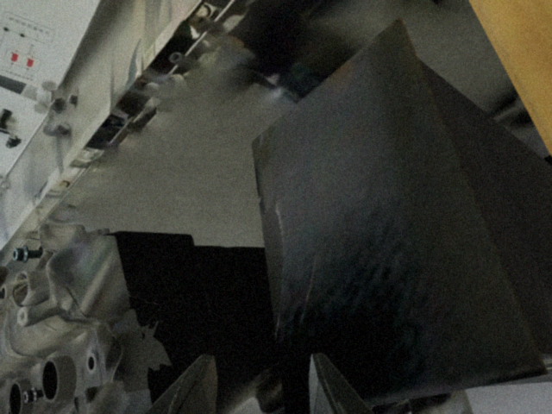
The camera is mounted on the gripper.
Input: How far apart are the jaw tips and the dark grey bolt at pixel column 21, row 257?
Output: roughly 262 millimetres
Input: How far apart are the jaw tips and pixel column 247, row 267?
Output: roughly 348 millimetres
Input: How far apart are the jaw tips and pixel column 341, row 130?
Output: roughly 222 millimetres
